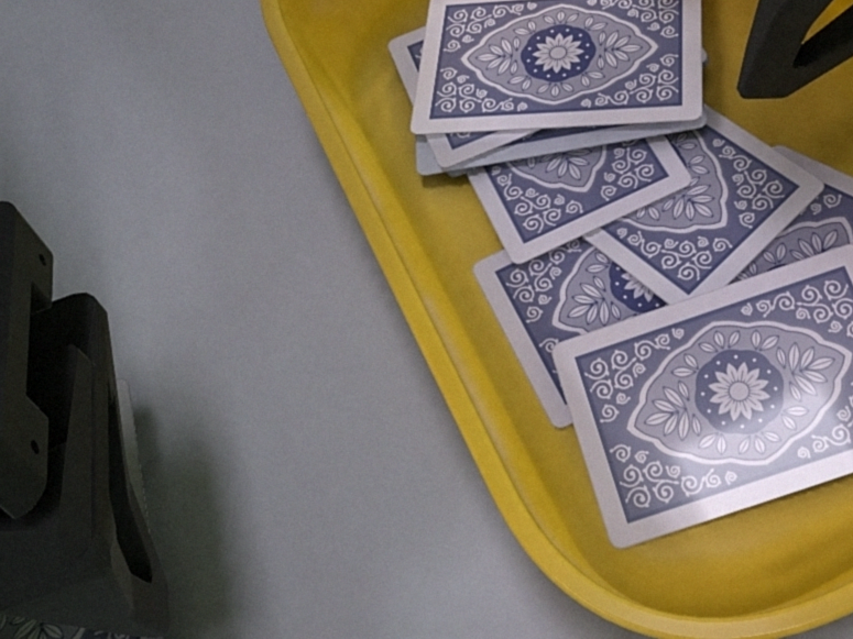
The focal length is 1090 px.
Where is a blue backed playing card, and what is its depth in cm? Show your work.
Position in the image: (565, 73)
Edge pixels: (420, 61), (702, 47)
Apparent size = √((702 - 420)² + (61 - 47)²) = 282 px
Actual size ≈ 8.7 cm
Distance from the camera = focal length × actual size / apparent size = 1090 × 8.7 / 282 = 33.6 cm
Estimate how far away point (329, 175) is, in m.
0.34
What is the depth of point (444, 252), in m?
0.32
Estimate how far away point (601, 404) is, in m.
0.28
